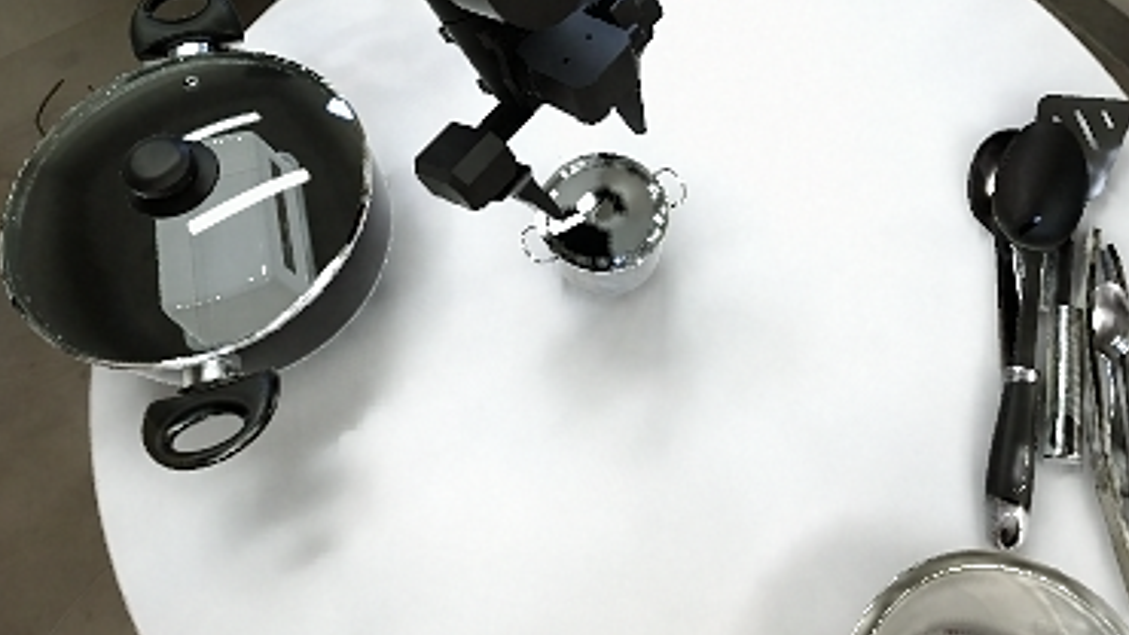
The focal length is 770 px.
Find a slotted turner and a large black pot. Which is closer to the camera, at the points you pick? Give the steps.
Slotted turner: pixel (1066, 367), depth ≈ 57.9 cm
Large black pot: pixel (245, 389), depth ≈ 48.3 cm
Compare the depths: 48.3 < 57.9
Closer: large black pot
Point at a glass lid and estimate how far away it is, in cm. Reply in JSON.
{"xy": [157, 230], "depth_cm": 50.4}
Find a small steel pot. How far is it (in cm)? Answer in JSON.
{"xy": [611, 285], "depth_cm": 60.2}
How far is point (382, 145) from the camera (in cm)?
68.4
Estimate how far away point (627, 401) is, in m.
0.589
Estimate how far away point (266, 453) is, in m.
0.569
